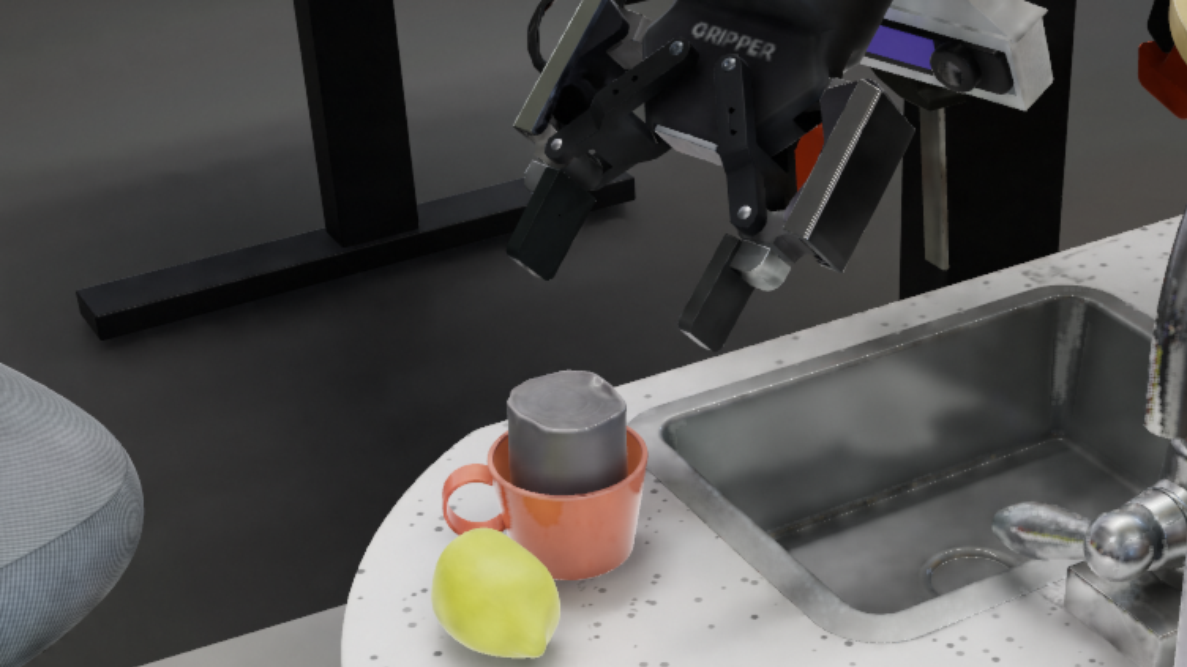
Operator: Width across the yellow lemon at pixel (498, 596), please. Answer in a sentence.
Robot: To grasp the yellow lemon at pixel (498, 596), the gripper must open about 1.9 inches.
